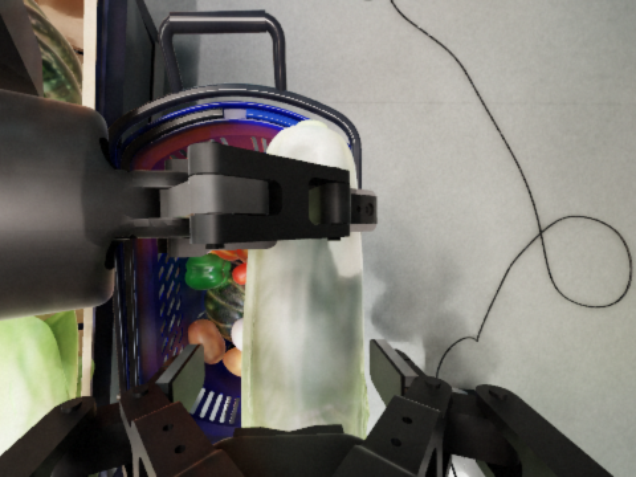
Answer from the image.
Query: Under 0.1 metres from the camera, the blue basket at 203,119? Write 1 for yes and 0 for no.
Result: 0
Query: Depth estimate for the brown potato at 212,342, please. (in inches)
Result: 18.0 inches
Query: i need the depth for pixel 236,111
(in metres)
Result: 0.330 metres
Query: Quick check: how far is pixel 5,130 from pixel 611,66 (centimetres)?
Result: 114.9 centimetres
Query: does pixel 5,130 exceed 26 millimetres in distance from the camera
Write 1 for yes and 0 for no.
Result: 1
